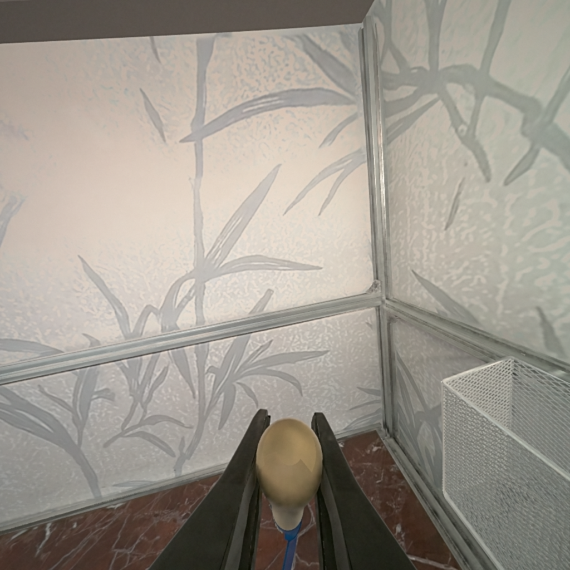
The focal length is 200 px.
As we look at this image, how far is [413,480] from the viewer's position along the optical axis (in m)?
0.46

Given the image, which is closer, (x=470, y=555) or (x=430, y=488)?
(x=470, y=555)

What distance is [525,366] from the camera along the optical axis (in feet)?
0.74

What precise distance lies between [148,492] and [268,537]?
350 millimetres

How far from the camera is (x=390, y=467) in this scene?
1.505 ft

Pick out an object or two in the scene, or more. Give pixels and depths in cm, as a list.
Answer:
- white mesh basket (511, 435): 15.9 cm

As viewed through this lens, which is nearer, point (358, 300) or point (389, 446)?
point (358, 300)

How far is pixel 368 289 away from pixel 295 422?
463 millimetres

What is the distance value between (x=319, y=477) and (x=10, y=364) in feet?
2.18

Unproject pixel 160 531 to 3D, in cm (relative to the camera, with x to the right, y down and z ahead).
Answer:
(-26.3, 52.0, 41.6)

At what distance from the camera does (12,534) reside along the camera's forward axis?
45.2cm

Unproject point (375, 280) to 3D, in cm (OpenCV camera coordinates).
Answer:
(22.0, -1.0, 47.9)

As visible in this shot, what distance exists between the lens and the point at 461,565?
0.34 metres

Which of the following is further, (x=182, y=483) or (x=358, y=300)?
(x=182, y=483)

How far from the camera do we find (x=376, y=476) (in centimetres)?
44.6

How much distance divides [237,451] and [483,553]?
0.63m

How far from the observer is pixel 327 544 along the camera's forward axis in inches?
2.47

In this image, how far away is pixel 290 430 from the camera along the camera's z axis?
0.06m
